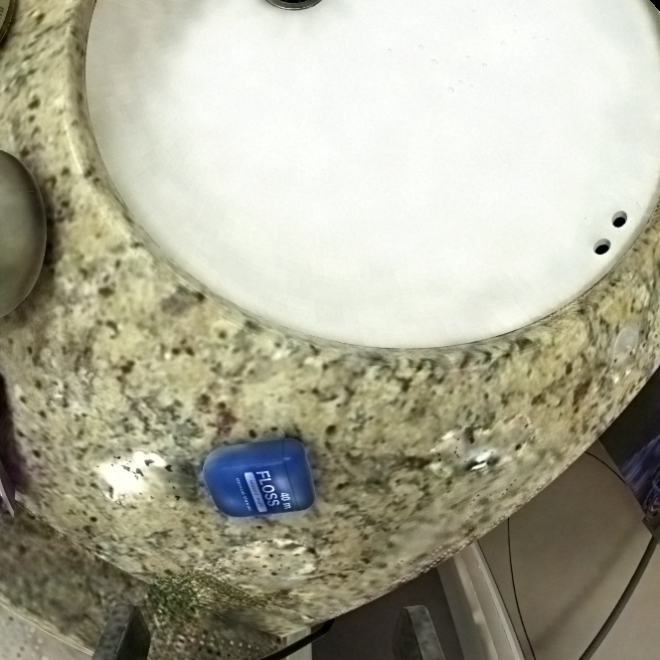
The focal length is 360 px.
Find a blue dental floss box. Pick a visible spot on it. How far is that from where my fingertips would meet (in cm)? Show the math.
Where the fingertips would meet: pixel (270, 609), depth ~ 9.2 cm
Blue dental floss box: pixel (255, 478), depth ~ 16.3 cm
Forward = object depth - fingertip depth = 16.3 - 9.2 = 7.1 cm
Right of the fingertips ~ -0.8 cm
Down from the fingertips ~ -2.1 cm
Total distance = sqrt(forward**2 + right**2 + down**2) = sqrt(7.1**2 + (-0.8)**2 + (-2.1)**2) = 7.4 cm
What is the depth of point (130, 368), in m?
0.161
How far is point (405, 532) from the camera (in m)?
0.207
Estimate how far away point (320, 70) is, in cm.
21.4
